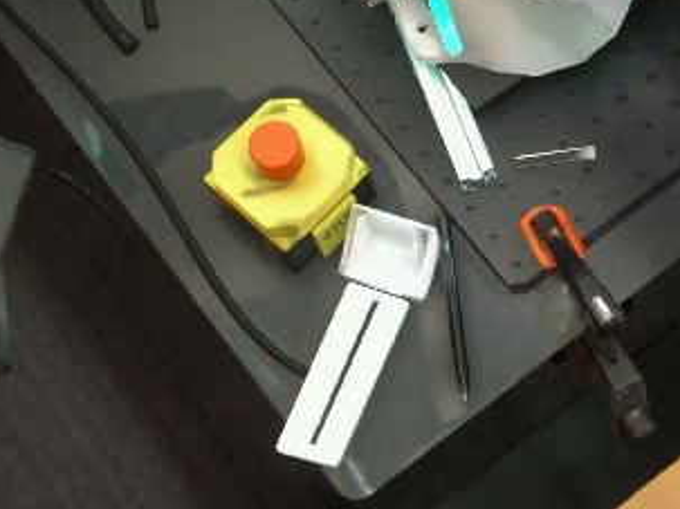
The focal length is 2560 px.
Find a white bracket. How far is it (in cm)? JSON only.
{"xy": [382, 243], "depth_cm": 166.3}
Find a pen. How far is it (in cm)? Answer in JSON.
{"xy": [458, 359], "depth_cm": 162.2}
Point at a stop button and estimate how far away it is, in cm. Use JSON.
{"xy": [304, 158], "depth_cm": 162.3}
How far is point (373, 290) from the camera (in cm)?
165.2
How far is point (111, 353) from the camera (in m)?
2.429
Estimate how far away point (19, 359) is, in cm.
243.4
